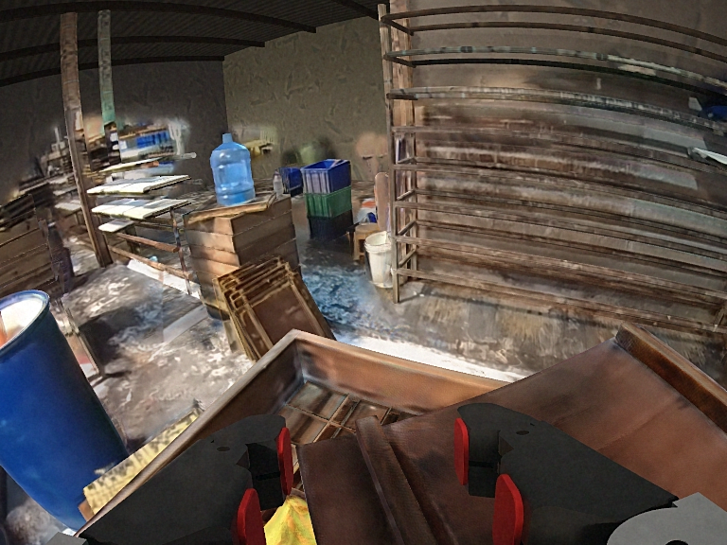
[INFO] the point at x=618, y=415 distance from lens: 0.282 meters.
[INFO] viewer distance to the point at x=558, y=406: 0.314 meters.
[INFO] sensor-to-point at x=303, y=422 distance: 0.439 meters.
